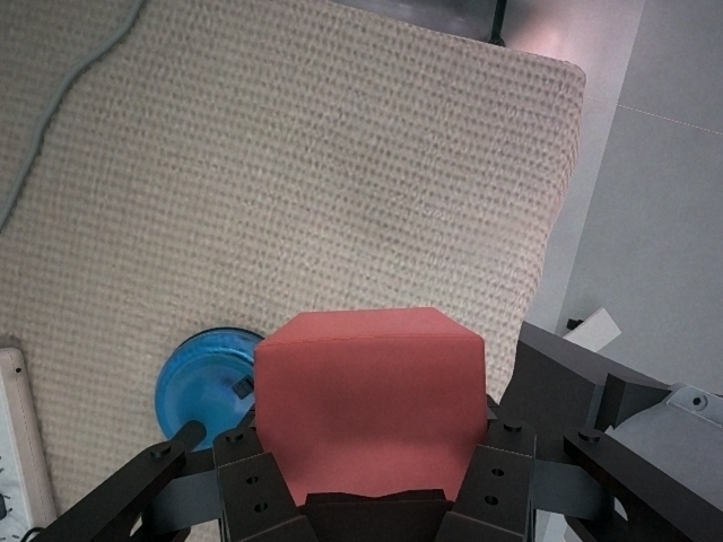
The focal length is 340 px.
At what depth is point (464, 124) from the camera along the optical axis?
1.138 ft

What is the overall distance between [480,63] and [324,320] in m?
0.331

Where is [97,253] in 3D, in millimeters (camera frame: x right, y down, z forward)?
(-274, -18, 357)

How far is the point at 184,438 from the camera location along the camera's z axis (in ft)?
1.031

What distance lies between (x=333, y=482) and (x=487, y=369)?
0.975ft

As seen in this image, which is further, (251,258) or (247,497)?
(251,258)

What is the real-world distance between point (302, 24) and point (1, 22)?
30.0 cm

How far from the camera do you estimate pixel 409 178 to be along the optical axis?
351 millimetres

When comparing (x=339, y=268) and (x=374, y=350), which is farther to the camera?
(x=339, y=268)

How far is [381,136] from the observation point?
0.348 m

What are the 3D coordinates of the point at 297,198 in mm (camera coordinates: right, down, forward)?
(-66, -75, 352)

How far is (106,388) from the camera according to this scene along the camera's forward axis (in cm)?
36.7

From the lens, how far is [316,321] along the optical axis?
0.141 m

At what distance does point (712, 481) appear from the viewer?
0.871 ft

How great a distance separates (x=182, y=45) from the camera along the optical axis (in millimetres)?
343

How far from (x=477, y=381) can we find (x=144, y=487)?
90mm

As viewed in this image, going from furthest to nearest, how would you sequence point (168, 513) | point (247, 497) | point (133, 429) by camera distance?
point (133, 429) → point (168, 513) → point (247, 497)

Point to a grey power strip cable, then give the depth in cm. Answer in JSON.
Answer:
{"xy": [9, 200], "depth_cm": 34.7}
